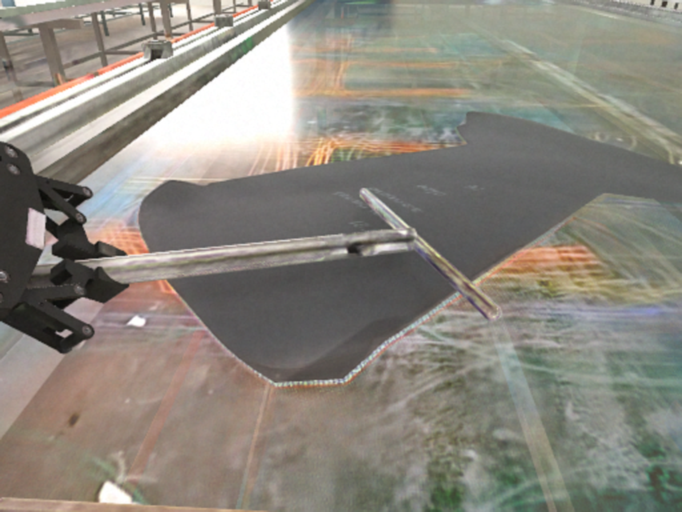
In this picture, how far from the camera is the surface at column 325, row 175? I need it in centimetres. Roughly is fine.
45 cm
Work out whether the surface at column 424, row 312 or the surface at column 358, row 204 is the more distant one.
the surface at column 358, row 204
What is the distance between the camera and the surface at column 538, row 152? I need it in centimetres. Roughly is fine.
52 cm
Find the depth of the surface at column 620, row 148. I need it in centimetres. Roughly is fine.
53 cm
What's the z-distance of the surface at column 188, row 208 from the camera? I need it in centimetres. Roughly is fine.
39 cm
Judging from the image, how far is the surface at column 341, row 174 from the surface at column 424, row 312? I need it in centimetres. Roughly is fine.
21 cm
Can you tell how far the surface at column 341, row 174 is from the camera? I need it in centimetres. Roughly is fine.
46 cm
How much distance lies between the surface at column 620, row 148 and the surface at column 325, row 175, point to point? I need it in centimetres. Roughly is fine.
32 cm
